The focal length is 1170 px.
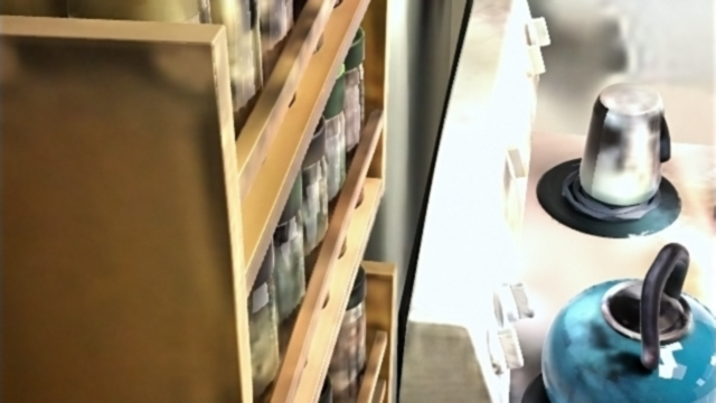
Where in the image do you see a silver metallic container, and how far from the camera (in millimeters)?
(608, 162), 1486 millimeters

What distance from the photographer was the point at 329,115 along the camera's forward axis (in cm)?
54.9

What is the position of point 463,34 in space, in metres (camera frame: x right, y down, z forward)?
(0.132, -0.208, 1.452)

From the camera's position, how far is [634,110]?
1.452 metres

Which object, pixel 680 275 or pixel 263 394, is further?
pixel 680 275

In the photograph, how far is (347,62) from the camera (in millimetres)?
584

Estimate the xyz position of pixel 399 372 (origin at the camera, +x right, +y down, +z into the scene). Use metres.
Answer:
(0.036, 0.148, 1.010)

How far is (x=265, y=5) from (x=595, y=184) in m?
1.147

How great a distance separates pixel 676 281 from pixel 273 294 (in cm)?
78.3

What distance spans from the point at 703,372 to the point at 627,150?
0.424 m

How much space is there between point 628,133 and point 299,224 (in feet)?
3.410

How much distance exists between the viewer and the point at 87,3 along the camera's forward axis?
0.317 meters

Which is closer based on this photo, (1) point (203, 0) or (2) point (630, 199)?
(1) point (203, 0)

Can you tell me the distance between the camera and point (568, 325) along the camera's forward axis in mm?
1159

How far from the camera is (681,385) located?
3.602 ft

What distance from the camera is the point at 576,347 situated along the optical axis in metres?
1.132

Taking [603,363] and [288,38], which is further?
[603,363]

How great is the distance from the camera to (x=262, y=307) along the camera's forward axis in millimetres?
442
